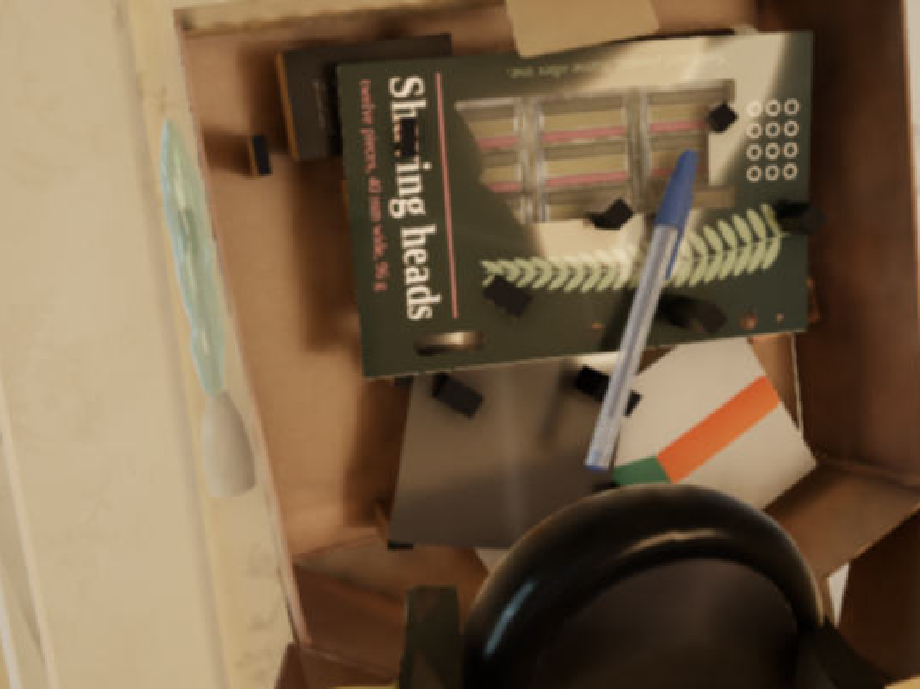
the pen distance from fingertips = 30.7 cm.
